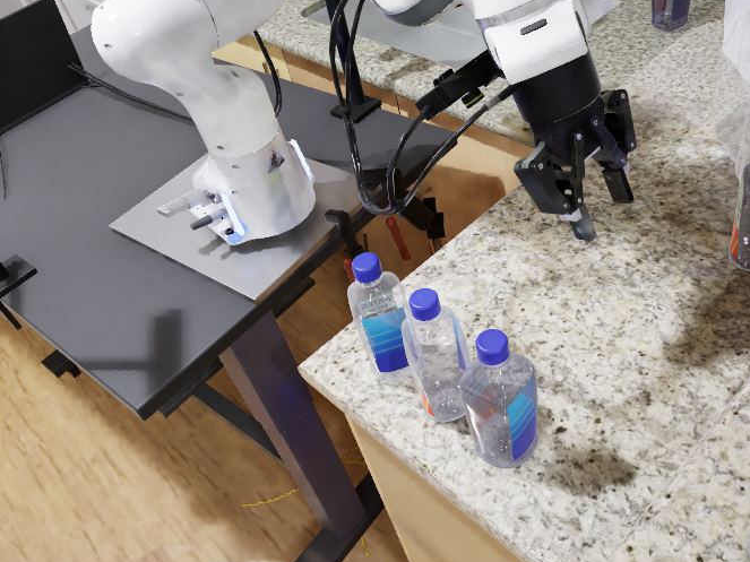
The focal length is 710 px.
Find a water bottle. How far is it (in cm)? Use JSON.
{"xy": [502, 403], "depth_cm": 66.5}
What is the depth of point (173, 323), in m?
1.047
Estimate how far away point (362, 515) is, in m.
1.559
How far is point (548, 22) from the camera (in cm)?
53.9
